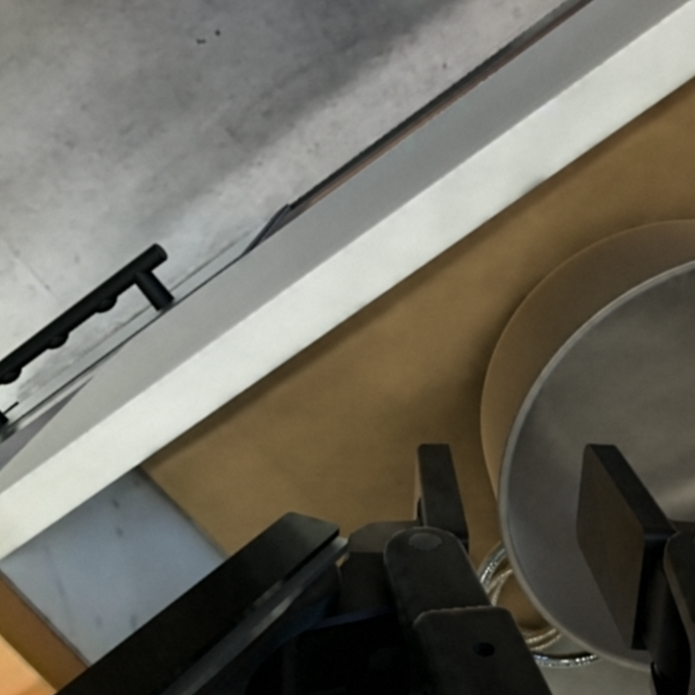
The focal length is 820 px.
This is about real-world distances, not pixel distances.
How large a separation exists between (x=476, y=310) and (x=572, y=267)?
4.0 centimetres

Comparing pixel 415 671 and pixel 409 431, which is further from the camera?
pixel 409 431

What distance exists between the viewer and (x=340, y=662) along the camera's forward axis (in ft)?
0.379

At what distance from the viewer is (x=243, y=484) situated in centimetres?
26.2

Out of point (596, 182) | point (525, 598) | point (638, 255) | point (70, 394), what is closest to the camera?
point (638, 255)

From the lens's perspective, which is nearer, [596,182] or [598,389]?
[596,182]

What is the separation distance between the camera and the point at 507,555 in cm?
20.0

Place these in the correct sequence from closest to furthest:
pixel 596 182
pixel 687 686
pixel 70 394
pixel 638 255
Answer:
pixel 687 686
pixel 638 255
pixel 596 182
pixel 70 394

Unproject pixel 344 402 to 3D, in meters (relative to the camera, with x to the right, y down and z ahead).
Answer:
(-0.001, 0.017, 0.253)

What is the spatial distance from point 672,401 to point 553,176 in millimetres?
83

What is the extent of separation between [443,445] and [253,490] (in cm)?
11.7

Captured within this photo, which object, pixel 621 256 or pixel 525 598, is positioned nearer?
pixel 621 256

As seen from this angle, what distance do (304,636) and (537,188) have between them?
15.8 cm

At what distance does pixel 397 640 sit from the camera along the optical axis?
4.59 inches

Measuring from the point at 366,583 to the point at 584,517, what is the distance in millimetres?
61

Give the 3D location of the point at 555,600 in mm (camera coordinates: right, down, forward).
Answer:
(54, 66, 216)

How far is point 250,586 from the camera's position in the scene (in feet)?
0.347

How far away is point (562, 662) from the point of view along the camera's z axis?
0.225m

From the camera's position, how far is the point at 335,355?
248mm

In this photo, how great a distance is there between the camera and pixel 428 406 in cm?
25.5

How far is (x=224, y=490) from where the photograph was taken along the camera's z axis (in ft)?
0.864

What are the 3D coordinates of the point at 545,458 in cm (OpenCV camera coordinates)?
(6.3, 3.5, 25.9)

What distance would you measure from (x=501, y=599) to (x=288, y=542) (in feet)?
0.615
